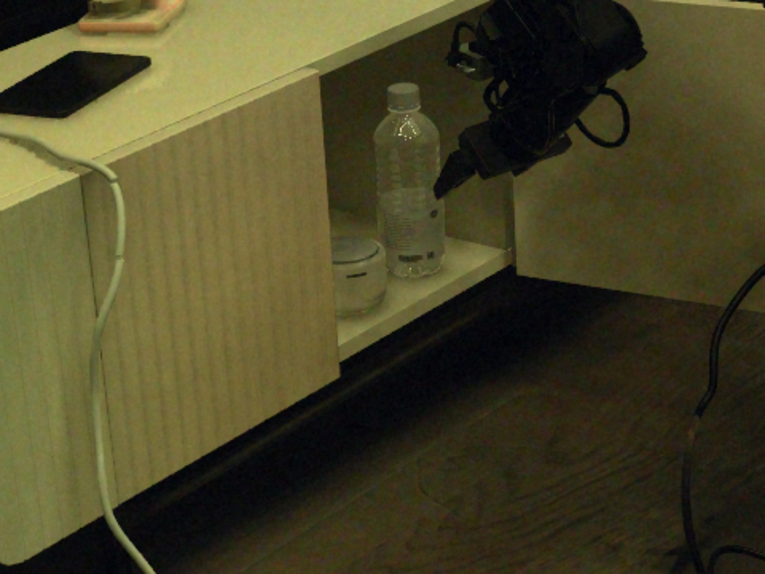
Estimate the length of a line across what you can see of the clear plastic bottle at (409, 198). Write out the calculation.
True size ≈ 16.9 cm
Edge pixels: (405, 110), (413, 277)
Size in pixels = sqrt((413 - 405)^2 + (277 - 110)^2) = 167 px
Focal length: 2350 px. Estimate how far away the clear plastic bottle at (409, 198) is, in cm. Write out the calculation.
Distance from the camera = focal length * true size / size in pixels = 2350 * 16.9 / 167 = 237.8 cm
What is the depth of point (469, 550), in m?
2.142
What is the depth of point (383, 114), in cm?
243.6
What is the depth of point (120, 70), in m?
2.089
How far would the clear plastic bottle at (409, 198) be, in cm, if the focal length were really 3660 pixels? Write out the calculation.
Distance from the camera = focal length * true size / size in pixels = 3660 * 16.9 / 167 = 370.4 cm
